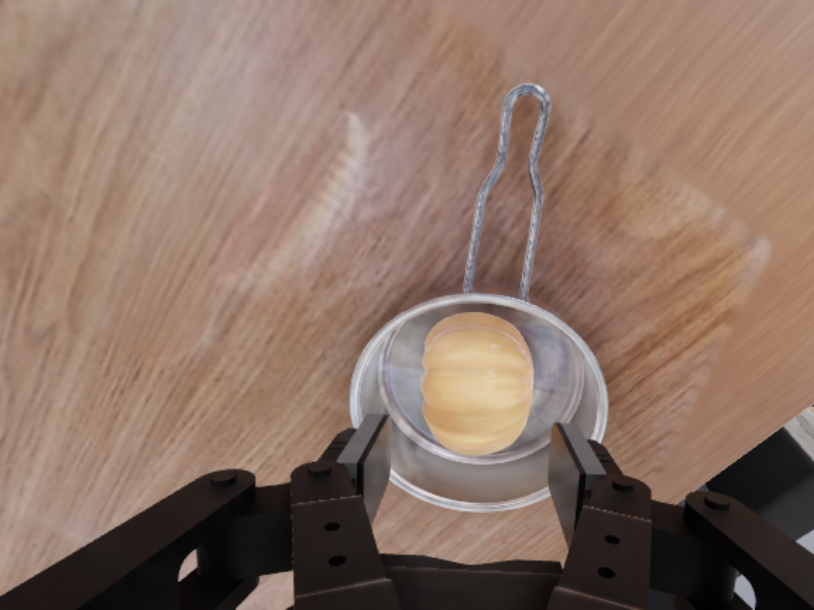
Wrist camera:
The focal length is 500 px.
The spot at [17, 422] — depth? Tell me briefly.
Its depth is about 24.0 centimeters.

The spot at [292, 389] — depth? Tell me briefly.
Its depth is about 22.6 centimeters.

Sideways, where's the spot at [17, 422] compared to the fingertips? Tell me briefly.
My estimate is 21.8 centimeters to the left.

